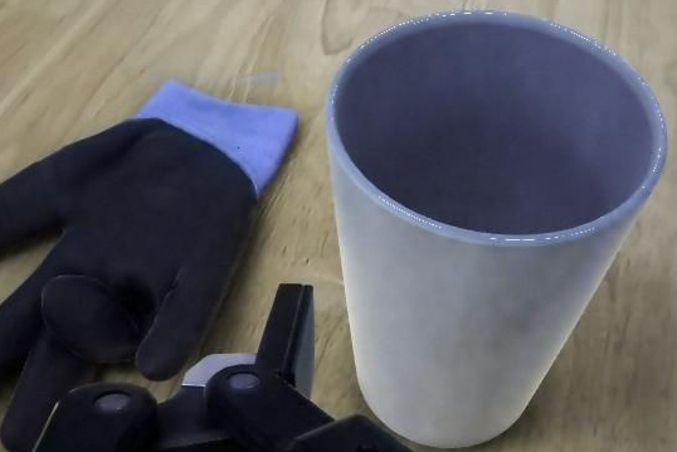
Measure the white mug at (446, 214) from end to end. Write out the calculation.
True span: about 12.2 cm
Edge pixels: (357, 372), (557, 22)
Apparent span = sqrt((557 - 357)^2 + (372 - 22)^2) = 403 px
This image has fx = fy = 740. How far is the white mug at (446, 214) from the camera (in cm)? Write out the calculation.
Distance from the camera = focal length * true span / apparent span = 740 * 12.2 / 403 = 22.4 cm
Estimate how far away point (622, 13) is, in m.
0.428
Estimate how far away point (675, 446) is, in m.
0.275
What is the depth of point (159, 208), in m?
0.309
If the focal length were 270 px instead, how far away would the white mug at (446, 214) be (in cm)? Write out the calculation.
Distance from the camera = focal length * true span / apparent span = 270 * 12.2 / 403 = 8.2 cm
